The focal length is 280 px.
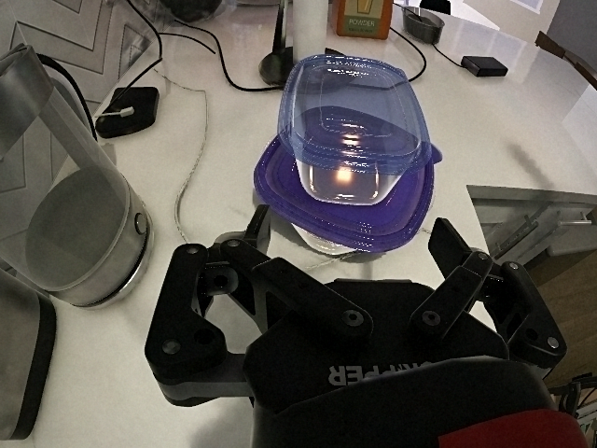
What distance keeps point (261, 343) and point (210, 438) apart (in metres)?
0.210

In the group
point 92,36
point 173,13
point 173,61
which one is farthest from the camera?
point 173,13

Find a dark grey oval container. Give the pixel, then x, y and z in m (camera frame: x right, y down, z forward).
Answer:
(410, 26), at (0.303, -0.532, 0.596)

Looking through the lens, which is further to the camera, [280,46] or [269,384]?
[280,46]

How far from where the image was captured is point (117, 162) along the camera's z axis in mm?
360

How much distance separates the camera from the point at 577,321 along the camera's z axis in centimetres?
104.6

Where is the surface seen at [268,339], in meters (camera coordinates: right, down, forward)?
(-0.008, 0.031, 0.073)

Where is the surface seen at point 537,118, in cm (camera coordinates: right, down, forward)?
(56.2, -24.9, 46.7)

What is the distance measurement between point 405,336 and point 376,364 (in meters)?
0.014

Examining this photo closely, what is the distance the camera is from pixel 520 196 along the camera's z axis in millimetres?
366

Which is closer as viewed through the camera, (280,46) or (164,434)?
(164,434)

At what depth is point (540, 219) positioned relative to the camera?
45.7 cm

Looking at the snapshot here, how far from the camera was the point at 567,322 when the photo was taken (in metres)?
1.053

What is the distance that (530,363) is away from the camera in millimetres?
66

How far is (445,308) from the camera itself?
0.075 metres

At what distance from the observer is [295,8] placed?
0.369 meters

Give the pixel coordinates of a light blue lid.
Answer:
[349,117]

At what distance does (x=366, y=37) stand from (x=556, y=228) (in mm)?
672
